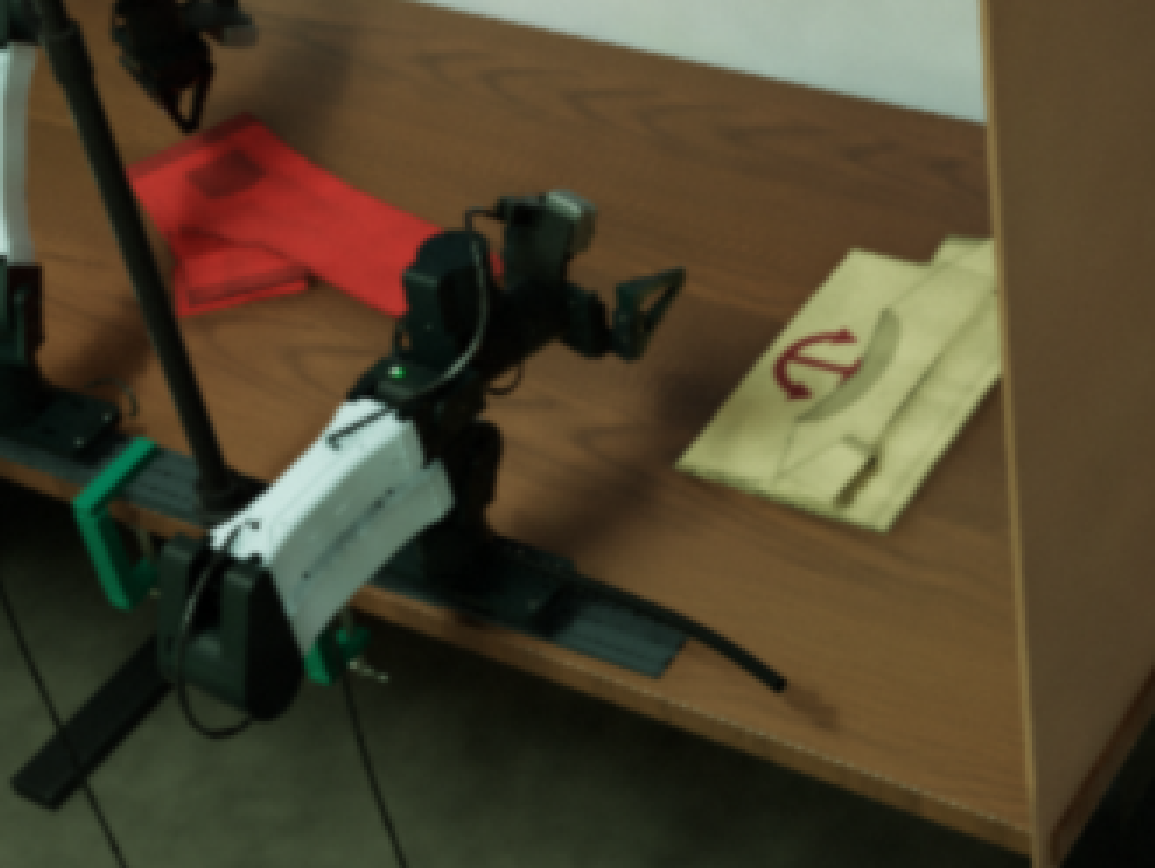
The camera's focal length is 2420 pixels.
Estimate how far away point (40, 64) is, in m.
2.770
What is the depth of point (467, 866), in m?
2.792
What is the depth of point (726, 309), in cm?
226.1
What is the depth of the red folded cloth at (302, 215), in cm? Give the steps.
True size ≈ 28.4 cm
Endpoints: (150, 215), (413, 215)
Size in pixels = 413 - 150 = 263 px
Depth = focal length * true size / size in pixels = 2420 * 28.4 / 263 = 261.3 cm
